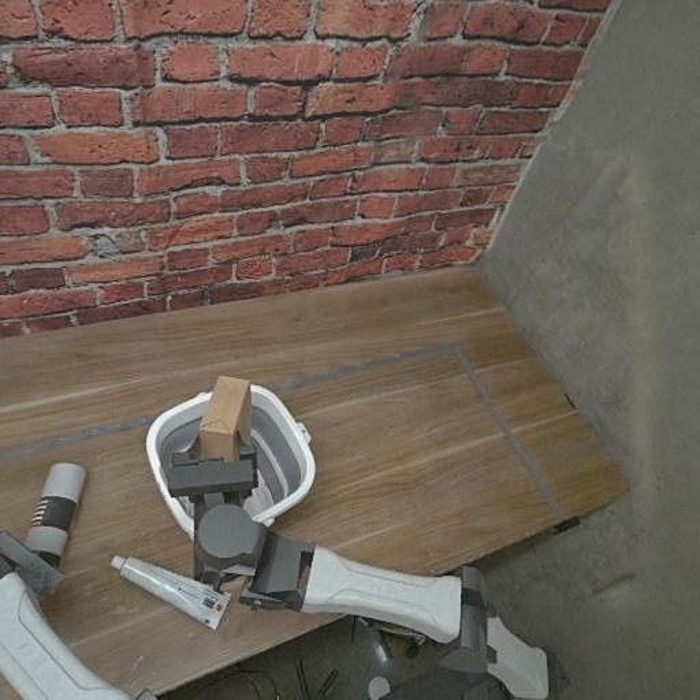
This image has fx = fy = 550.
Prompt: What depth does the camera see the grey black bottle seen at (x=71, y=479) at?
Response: It's 93.7 cm away.

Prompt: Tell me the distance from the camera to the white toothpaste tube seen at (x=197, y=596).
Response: The depth is 91.1 cm.

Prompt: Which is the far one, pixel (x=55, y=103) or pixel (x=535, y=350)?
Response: Pixel (x=535, y=350) is the more distant one.

